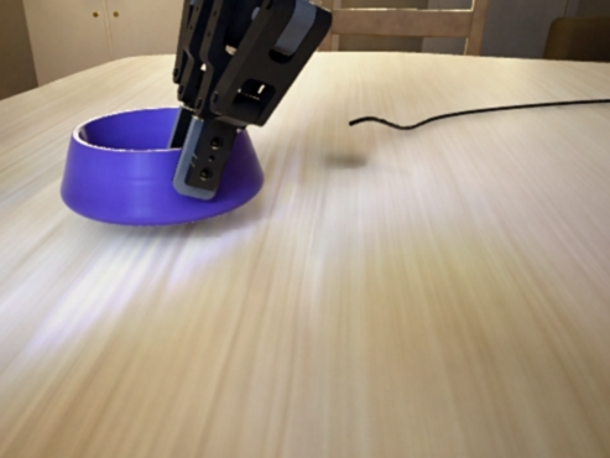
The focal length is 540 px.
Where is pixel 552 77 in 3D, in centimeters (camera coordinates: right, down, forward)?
(32.8, -20.2, 75.4)

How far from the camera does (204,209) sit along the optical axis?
274 mm

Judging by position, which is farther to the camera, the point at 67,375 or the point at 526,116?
the point at 526,116

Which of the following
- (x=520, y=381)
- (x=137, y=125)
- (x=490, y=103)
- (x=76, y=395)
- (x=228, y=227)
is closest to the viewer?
(x=76, y=395)

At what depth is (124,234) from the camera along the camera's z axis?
306 millimetres

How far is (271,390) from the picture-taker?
0.652ft

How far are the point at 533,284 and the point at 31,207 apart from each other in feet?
0.979

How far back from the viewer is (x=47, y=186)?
0.367 meters

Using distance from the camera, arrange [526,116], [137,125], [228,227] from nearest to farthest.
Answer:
[228,227], [137,125], [526,116]

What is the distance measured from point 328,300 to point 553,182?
23.1cm

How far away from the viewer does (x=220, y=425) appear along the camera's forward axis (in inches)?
7.18

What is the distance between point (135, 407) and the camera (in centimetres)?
18.7

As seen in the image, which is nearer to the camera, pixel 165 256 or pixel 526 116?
pixel 165 256

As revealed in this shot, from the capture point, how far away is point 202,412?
187 mm

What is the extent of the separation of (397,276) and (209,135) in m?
0.117

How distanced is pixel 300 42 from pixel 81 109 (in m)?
0.427

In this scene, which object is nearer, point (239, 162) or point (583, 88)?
point (239, 162)

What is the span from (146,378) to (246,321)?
2.06 inches

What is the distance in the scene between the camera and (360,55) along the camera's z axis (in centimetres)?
90.7

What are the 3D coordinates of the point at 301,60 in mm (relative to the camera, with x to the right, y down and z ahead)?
(-2, -67, 216)

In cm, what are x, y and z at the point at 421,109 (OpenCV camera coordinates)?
(12.2, -12.6, 58.5)

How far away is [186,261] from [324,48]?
1.217 meters

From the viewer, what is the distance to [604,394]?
0.680 feet
